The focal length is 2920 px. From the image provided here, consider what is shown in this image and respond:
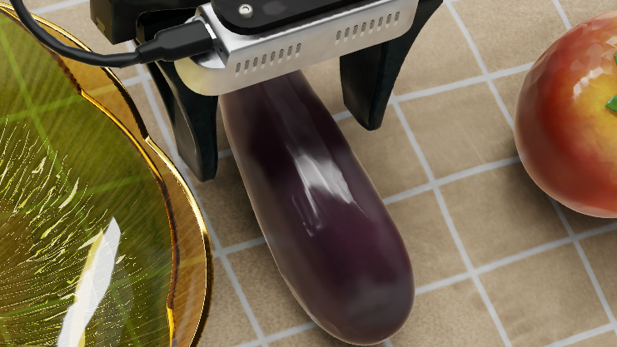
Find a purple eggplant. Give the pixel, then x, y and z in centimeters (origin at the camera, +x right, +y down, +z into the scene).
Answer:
[355,235], at (1.7, 2.3, 109.6)

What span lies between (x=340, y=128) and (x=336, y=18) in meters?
0.174

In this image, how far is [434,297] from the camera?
3.764ft

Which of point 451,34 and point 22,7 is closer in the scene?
point 22,7

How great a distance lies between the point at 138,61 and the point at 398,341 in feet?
0.689

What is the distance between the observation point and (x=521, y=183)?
1.179 m

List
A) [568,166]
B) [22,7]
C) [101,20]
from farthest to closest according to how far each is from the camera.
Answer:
[568,166], [101,20], [22,7]

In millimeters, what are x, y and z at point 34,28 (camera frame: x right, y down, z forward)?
(-92, -48, 976)

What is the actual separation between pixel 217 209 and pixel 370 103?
7.2 cm

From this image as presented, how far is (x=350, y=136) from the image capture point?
3.818 feet

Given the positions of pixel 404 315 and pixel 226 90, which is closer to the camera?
pixel 226 90

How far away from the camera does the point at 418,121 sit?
3.855 feet

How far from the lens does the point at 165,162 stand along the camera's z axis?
3.524 feet

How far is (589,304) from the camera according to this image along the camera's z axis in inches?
45.86

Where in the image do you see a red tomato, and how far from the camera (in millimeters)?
[587,139], 1132 millimeters

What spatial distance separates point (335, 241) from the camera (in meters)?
1.095

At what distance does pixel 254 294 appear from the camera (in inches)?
44.21

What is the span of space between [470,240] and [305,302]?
0.089 m

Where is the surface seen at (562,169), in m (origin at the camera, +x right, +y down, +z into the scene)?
(0.099, -0.002, 1.143)
